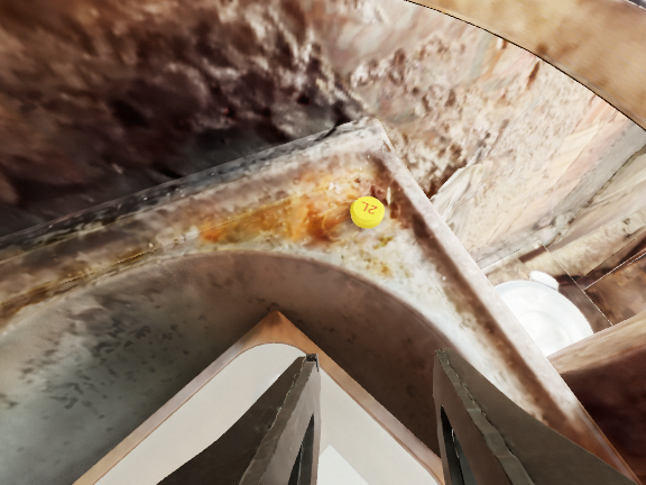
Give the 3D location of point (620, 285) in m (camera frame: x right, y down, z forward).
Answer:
(1.348, 0.195, 1.484)

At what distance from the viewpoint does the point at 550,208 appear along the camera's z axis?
3.188 feet

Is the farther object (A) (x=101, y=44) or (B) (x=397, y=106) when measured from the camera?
(B) (x=397, y=106)

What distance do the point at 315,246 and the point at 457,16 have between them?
21.7 cm

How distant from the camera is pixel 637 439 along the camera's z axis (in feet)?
0.797

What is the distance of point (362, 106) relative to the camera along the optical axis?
35.3 centimetres

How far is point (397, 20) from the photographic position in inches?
11.50

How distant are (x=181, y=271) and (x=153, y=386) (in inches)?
5.89

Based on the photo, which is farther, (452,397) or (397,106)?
(397,106)

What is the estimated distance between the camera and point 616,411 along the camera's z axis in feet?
0.842

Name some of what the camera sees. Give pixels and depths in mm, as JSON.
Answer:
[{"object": "yellow bottle cap", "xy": [365, 218], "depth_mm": 320}]

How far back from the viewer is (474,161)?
1.792 feet

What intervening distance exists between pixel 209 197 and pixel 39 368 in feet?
0.650

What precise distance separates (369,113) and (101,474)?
388mm

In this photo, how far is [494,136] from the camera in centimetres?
51.1

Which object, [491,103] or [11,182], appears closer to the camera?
[11,182]

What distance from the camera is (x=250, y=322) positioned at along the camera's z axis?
399 mm

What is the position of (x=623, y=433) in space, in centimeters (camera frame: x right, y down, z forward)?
(23.4, 14.9, 25.5)
